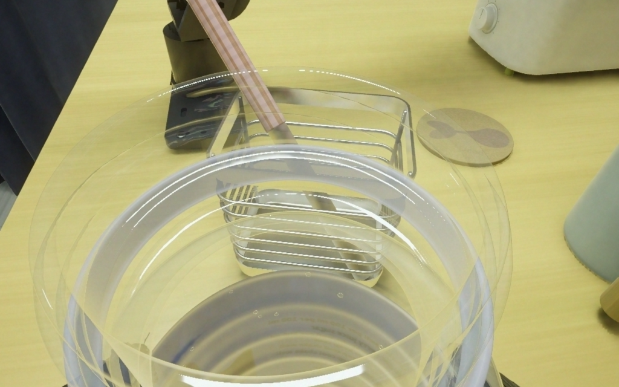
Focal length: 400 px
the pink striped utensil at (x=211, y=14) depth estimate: 226 mm
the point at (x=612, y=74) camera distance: 485 mm
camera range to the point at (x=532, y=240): 296 mm
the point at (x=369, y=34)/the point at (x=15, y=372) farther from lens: the point at (x=369, y=34)
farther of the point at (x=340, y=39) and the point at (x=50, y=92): the point at (x=50, y=92)
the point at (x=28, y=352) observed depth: 231 mm
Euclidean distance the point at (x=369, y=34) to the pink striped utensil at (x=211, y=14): 380 mm
